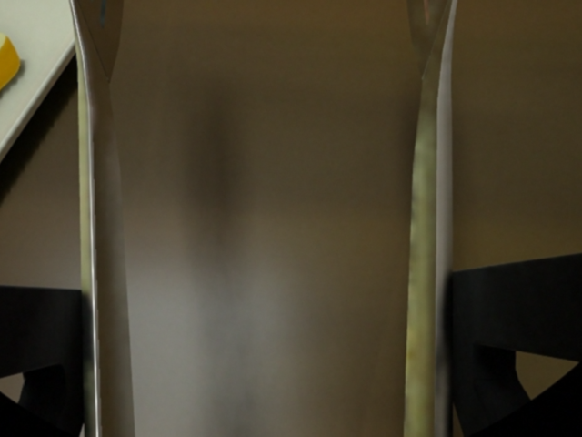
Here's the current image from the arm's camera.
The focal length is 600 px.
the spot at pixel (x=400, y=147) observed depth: 203 millimeters
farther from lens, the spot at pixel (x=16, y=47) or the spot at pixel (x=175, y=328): the spot at pixel (x=16, y=47)
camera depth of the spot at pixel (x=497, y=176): 199 millimeters
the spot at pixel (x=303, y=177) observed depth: 197 millimeters
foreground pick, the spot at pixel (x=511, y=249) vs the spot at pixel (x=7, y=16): the spot at pixel (x=511, y=249)
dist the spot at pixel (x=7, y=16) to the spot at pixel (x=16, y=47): 17 millimeters
